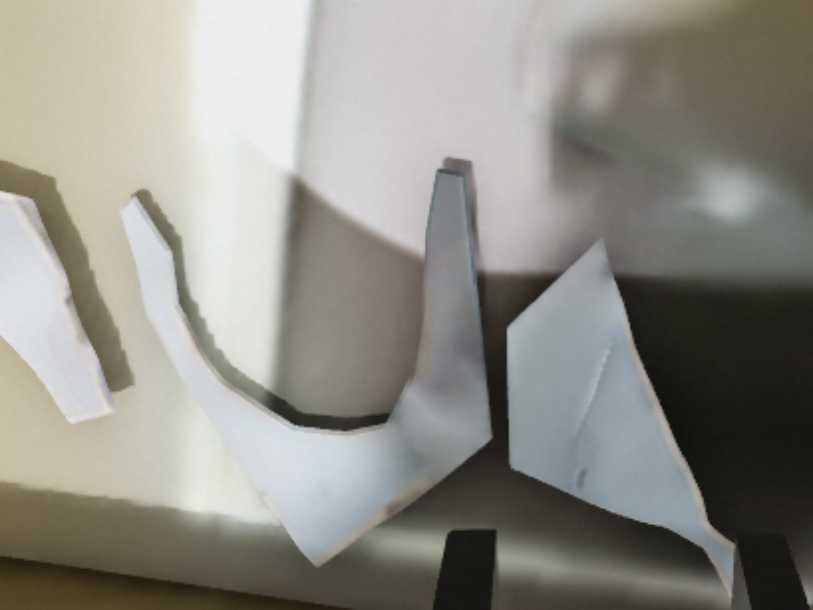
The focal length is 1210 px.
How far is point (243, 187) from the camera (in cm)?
27.8
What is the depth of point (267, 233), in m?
0.280
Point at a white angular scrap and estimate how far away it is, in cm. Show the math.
Position in the image: (557, 426)
Opposite edges: (530, 476), (665, 418)
Apparent size = √((665 - 530)² + (476 - 418)²) = 147 px
Actual size ≈ 3.6 cm
Depth = focal length × actual size / apparent size = 1210 × 3.6 / 147 = 29.6 cm
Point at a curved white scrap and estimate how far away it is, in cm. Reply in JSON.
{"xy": [436, 422], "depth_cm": 28.5}
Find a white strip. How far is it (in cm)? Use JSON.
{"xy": [18, 277], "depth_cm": 27.5}
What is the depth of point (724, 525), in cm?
29.4
